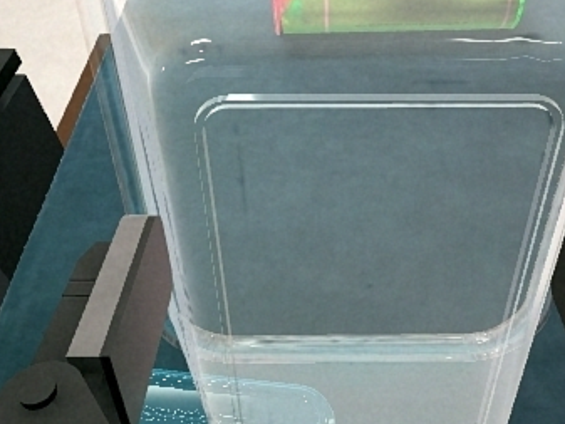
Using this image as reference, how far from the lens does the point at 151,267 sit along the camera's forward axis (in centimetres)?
12.2

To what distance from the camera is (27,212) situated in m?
0.568

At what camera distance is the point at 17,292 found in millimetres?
411

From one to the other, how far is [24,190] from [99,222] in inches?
6.21

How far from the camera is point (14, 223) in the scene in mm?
549

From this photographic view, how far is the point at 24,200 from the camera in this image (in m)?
0.561

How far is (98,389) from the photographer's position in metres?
0.098

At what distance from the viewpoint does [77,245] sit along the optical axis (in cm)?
42.9

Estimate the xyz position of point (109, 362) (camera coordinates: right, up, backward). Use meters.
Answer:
(-0.026, -0.023, -0.099)

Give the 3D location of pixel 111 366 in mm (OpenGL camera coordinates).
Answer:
(-26, -24, -99)

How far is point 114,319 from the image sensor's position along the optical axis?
0.340 ft

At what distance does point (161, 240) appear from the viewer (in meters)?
0.129

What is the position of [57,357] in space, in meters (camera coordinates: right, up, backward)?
(-0.036, -0.023, -0.103)
